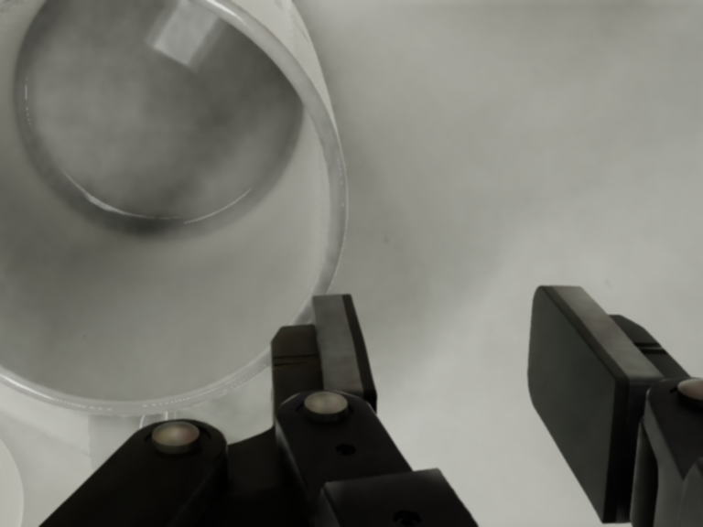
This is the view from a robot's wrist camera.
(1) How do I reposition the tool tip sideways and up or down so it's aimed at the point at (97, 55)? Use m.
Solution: 0.068 left, 0.034 up
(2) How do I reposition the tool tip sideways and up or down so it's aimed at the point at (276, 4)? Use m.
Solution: 0.026 left, 0.051 up
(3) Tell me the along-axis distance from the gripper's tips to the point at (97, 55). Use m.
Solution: 0.099
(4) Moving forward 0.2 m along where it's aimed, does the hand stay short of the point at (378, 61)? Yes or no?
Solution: no
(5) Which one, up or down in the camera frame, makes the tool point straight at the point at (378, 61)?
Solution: up
